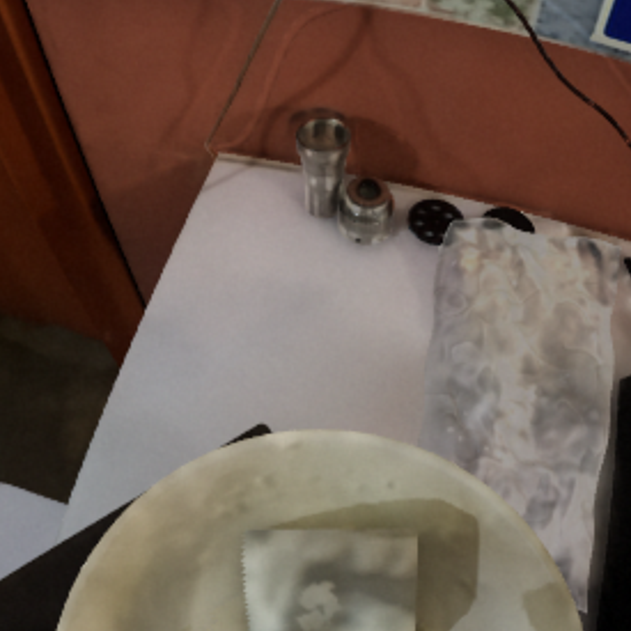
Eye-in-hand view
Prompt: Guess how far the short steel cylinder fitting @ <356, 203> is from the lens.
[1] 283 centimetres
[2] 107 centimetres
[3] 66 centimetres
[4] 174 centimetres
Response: 3

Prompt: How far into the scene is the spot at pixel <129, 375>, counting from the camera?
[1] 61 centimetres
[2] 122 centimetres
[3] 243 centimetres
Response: 1

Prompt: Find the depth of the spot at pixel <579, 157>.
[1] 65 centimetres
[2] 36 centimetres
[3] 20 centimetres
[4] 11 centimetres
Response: 1

